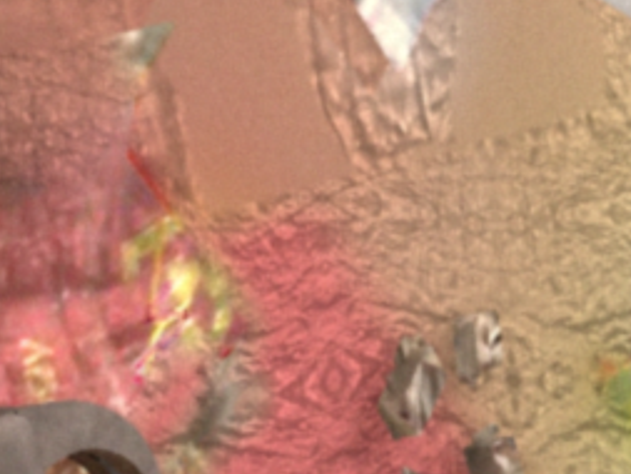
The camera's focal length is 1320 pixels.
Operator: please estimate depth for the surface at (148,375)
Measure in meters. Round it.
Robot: Depth: 0.44 meters.
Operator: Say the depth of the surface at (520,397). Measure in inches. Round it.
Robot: 23 inches.
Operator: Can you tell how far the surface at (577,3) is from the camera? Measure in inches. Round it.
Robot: Close to 26 inches.
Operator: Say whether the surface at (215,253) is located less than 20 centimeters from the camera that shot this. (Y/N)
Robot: N
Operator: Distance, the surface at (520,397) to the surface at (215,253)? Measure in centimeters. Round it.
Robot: About 18 centimeters, straight-line.
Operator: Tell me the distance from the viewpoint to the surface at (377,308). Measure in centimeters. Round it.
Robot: Roughly 53 centimeters from the viewpoint.
